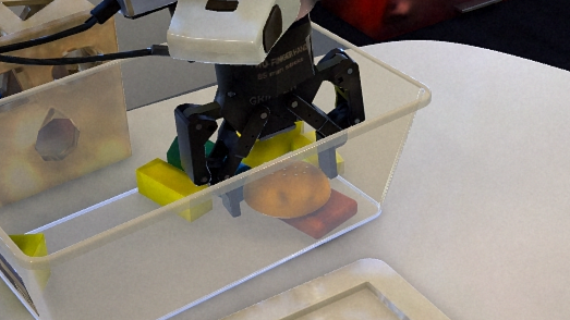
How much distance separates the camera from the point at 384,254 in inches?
31.89

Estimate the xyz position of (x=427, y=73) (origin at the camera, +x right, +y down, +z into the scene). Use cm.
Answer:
(14.0, -8.5, 104.7)

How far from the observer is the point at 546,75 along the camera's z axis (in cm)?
103.7

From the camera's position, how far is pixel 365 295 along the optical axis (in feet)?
2.496

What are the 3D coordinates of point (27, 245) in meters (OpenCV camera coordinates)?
(-0.186, 0.062, 0.760)

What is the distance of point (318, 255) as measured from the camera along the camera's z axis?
0.810m

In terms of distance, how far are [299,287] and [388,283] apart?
0.065 metres

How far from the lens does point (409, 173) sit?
35.47 inches

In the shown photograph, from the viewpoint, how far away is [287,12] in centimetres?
69.8

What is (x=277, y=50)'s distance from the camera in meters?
0.729

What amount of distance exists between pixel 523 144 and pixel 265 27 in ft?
1.159

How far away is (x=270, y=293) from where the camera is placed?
0.774m

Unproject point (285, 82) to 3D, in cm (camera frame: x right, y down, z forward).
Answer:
(0.0, -5.5, 74.8)

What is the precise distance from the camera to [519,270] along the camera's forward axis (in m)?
0.791
